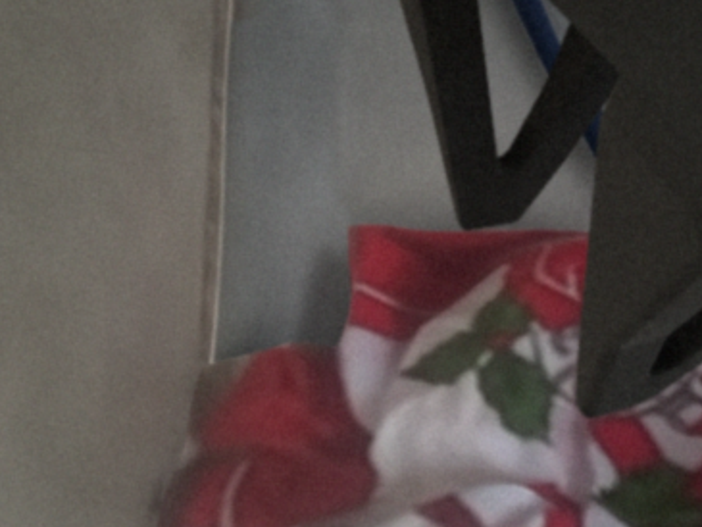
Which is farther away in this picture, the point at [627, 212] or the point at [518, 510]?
point at [518, 510]
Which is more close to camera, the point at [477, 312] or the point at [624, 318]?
point at [624, 318]
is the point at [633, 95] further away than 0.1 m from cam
no
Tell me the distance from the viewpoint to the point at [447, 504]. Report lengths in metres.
0.154
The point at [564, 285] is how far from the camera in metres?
0.200
